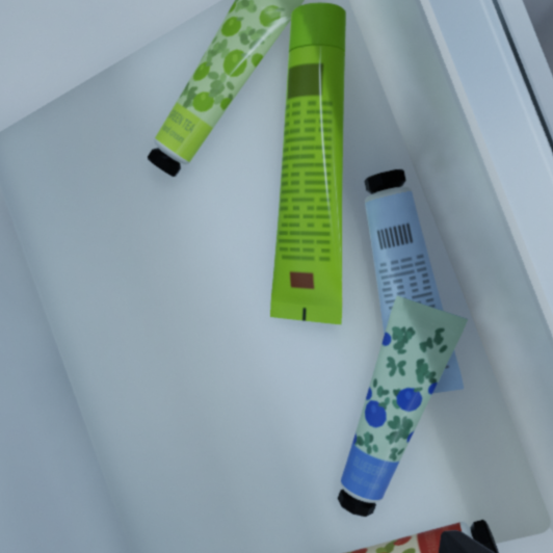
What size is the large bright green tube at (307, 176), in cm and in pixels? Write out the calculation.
Actual size ≈ 14.0 cm
Edge pixels: (306, 321), (309, 46)
Size in the image = √((309 − 306)² + (321 − 46)²) = 275 px
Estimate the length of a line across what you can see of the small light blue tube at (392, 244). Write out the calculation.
Actual size ≈ 5.6 cm
Edge pixels: (378, 191), (407, 299)
Size in the image = √((407 − 378)² + (299 − 191)²) = 112 px
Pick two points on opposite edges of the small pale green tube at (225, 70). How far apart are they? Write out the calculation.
Actual size ≈ 2.8 cm
Edge pixels: (203, 55), (244, 83)
Size in the image = √((244 − 203)² + (83 − 55)²) = 50 px
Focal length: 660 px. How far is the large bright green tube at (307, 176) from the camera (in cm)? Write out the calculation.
Distance from the camera = focal length × actual size / size in the image = 660 × 14.0 / 275 = 33.6 cm
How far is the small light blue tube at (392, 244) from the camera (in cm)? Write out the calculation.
Distance from the camera = focal length × actual size / size in the image = 660 × 5.6 / 112 = 33.0 cm
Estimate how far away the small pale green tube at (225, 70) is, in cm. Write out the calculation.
Distance from the camera = focal length × actual size / size in the image = 660 × 2.8 / 50 = 37.0 cm
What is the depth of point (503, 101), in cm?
22.1
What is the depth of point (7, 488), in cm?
36.4
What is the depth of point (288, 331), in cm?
37.5
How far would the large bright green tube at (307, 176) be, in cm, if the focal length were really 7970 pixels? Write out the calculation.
Distance from the camera = focal length × actual size / size in the image = 7970 × 14.0 / 275 = 405.7 cm
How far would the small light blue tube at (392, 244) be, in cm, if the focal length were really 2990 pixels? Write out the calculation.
Distance from the camera = focal length × actual size / size in the image = 2990 × 5.6 / 112 = 149.5 cm
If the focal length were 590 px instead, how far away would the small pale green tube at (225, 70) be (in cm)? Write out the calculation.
Distance from the camera = focal length × actual size / size in the image = 590 × 2.8 / 50 = 33.0 cm
